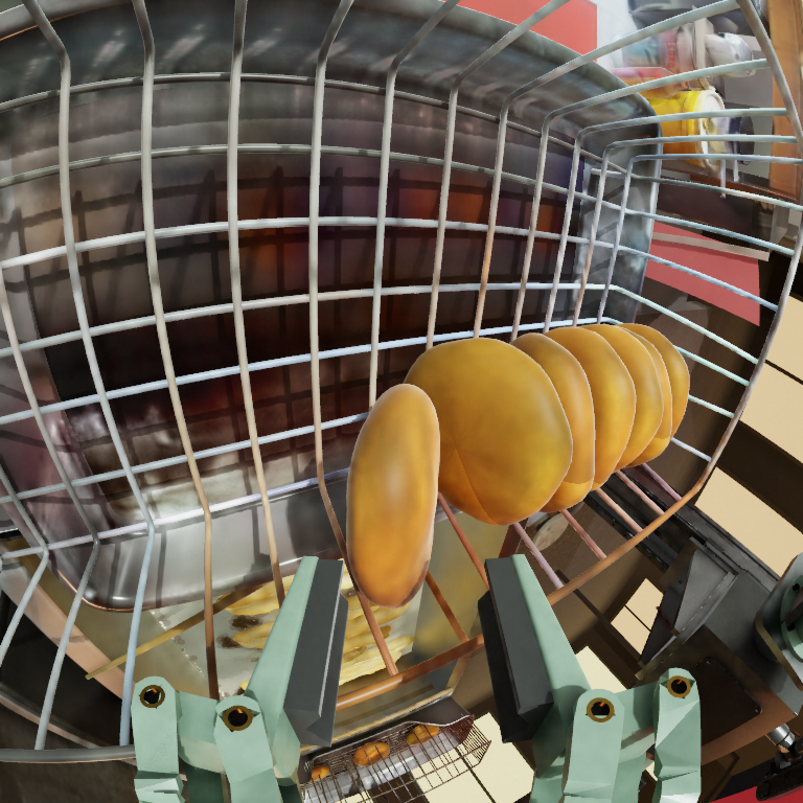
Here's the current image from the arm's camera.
From one end to the other, the fried cake located at [374, 506] is roughly 8 cm.
The vector from the wire basket located at [235, 283] to the fried cake located at [374, 506] has a length of 9 cm.
To fit around the fried cake located at [374, 506], the fingers should spread 3 cm.
